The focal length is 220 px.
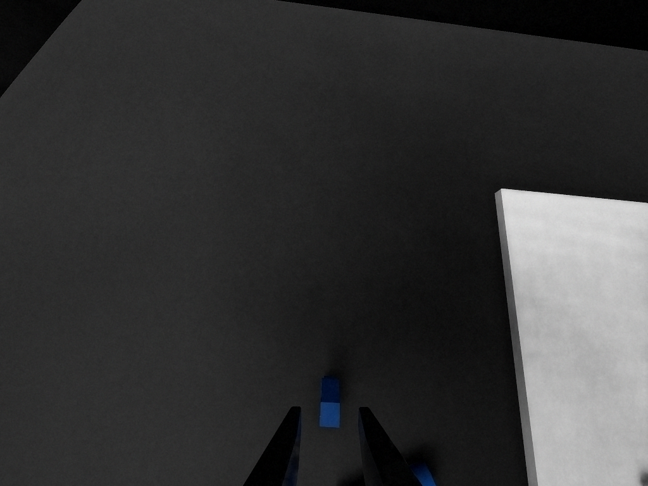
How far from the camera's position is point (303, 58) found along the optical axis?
20.5cm

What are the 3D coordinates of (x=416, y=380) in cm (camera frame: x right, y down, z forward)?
(5.4, 8.0, 13.0)

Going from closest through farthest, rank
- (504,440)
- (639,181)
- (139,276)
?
(504,440)
(139,276)
(639,181)

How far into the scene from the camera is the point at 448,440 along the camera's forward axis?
12.2cm

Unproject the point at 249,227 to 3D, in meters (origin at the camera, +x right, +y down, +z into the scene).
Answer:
(-0.053, -0.011, 0.158)

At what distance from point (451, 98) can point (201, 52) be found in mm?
230

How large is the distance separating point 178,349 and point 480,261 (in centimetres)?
20.1

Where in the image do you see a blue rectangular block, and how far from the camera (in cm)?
(331, 412), 10.3 cm

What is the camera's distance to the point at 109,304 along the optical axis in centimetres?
14.3

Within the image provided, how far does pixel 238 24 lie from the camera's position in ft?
0.716

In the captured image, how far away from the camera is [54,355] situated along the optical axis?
13.4 cm

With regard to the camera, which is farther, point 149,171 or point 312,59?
point 312,59

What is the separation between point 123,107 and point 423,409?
1.030 feet

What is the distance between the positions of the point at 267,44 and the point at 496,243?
26.0 cm

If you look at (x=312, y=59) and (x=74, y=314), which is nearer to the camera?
(x=74, y=314)

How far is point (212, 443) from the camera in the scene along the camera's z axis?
122mm

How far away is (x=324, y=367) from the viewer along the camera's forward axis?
13.2 cm

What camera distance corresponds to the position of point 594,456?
0.115 metres
